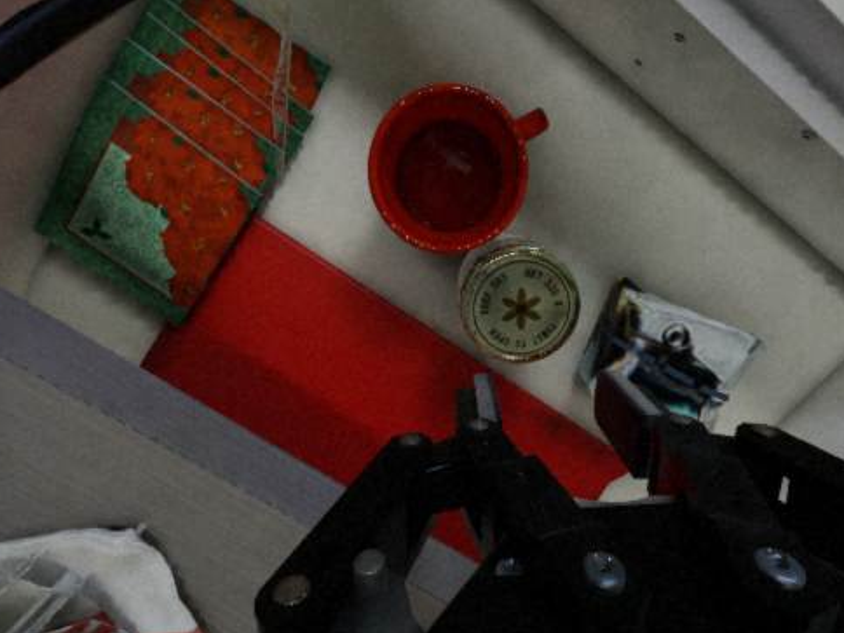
Compute the left/right, up/down and forward/back components of the move to the green orange packet at (211, 147), in the hand frame.
20.0 cm left, then 10.3 cm up, then 18.7 cm forward
How much reach is still needed along the approach axis to get level with the red mug at (424, 175)?
19.5 cm
Does the red mug at (424, 175) appear on the left or right relative to the tool tip?
left
How far left or right should I steer the arm to line up with point (35, 204)?
32.6 cm left
Would the gripper still be short of point (35, 204) after advancing 10 cm in the direction it points?
yep
